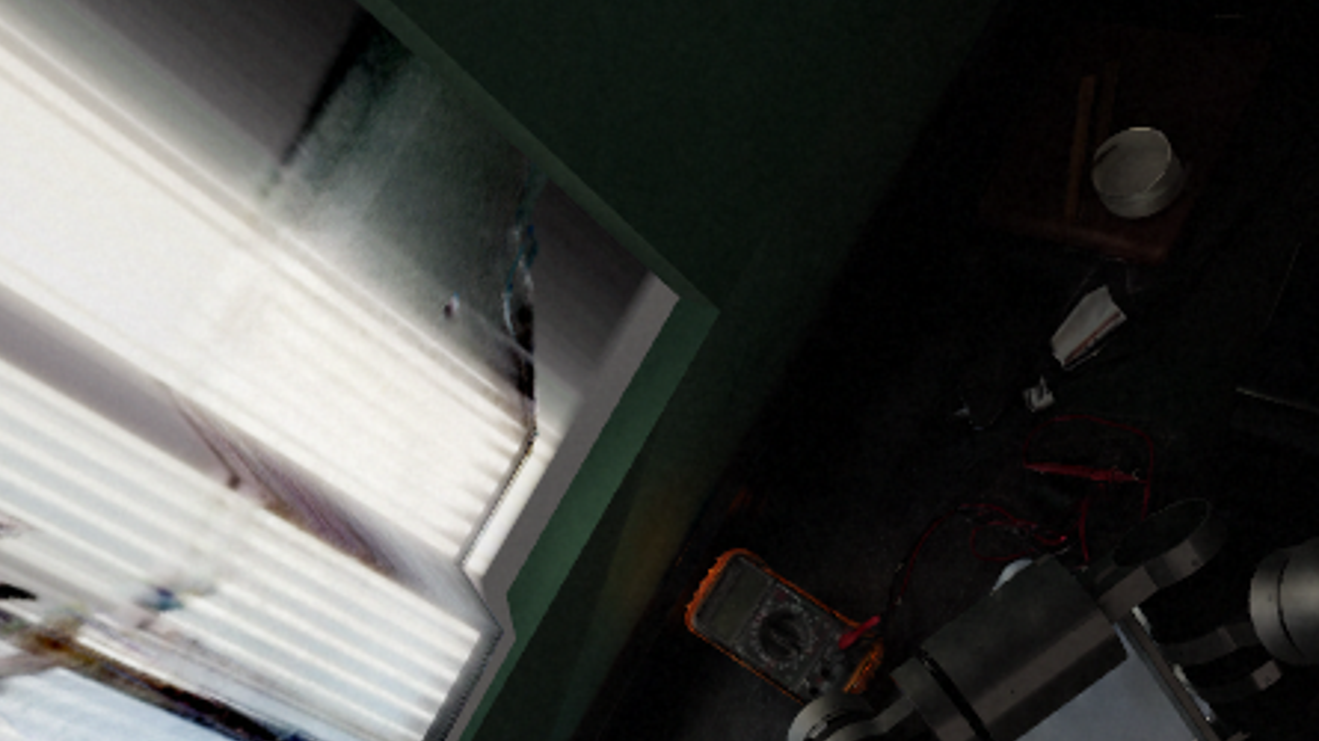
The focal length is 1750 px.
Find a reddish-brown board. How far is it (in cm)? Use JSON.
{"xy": [1190, 72], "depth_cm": 170.7}
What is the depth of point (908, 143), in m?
1.758
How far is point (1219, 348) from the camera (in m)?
1.583
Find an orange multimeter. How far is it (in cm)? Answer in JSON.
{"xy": [745, 609], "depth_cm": 163.1}
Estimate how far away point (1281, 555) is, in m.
1.086
